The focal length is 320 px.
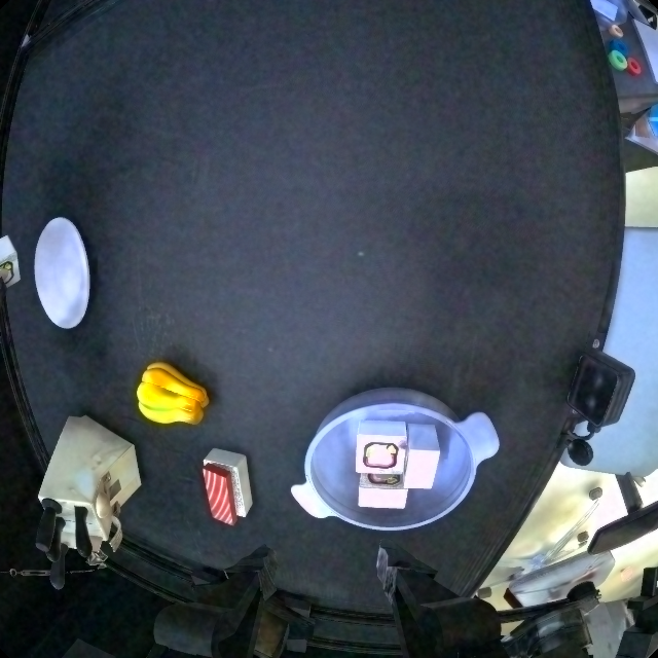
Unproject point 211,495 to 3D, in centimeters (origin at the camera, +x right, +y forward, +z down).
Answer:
(-11.3, 26.0, 15.9)

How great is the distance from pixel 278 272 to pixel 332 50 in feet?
0.589

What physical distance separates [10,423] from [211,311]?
490mm

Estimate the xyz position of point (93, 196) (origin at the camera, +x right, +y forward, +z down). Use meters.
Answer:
(-0.236, 0.236, -0.132)

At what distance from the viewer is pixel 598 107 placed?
14.2 centimetres

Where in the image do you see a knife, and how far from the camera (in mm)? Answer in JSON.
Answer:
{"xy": [83, 538], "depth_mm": 173}

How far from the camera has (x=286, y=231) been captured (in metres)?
0.216

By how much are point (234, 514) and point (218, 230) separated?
266 millimetres

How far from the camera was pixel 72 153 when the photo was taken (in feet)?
0.744

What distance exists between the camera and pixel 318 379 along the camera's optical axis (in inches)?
9.57

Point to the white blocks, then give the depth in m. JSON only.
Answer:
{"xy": [375, 496], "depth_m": 0.215}

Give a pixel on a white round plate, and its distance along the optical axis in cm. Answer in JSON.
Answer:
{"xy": [64, 250], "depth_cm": 25.6}

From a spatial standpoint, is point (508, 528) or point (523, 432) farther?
point (508, 528)

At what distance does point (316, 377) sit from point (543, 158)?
242 mm

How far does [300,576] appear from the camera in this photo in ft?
1.080

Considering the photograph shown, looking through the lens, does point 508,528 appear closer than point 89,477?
No

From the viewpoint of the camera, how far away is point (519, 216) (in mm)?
184

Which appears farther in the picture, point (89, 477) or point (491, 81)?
point (89, 477)

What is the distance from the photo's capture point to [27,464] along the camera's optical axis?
34.9 cm

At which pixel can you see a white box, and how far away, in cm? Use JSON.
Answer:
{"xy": [86, 470], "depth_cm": 24.0}

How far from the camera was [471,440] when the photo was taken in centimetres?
17.9
